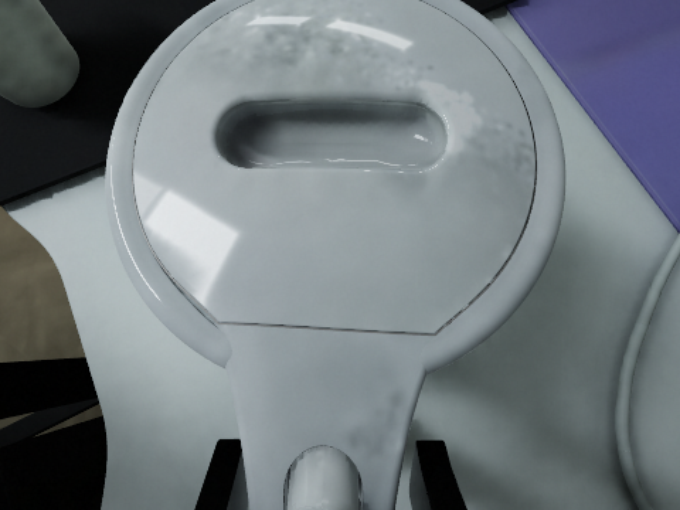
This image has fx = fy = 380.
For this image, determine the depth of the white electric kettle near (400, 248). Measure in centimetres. 8.8 centimetres
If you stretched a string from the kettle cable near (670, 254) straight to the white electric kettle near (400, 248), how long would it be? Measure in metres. 0.253 metres
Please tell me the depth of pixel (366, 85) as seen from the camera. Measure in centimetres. 9.5 centimetres
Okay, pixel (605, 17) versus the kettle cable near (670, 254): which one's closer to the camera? the kettle cable near (670, 254)
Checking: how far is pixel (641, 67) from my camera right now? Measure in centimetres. 28.4 centimetres
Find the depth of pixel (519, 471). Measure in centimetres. 22.5 centimetres
